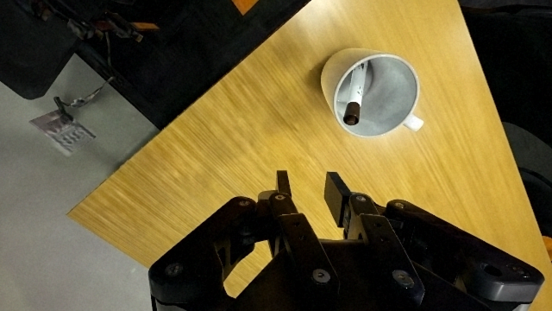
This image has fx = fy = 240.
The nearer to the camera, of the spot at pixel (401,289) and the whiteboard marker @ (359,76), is the spot at pixel (401,289).
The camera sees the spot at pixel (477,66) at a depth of 36 cm.
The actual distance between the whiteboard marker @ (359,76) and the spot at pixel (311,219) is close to 30 cm.
